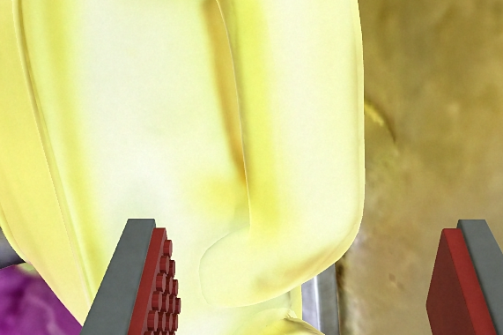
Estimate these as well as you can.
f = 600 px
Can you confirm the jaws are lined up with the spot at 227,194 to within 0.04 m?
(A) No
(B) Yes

B

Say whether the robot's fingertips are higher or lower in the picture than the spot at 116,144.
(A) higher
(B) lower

B

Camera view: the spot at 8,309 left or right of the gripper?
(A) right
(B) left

B

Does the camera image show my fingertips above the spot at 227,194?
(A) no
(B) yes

A

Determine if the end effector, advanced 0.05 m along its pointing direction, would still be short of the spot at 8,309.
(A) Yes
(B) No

A

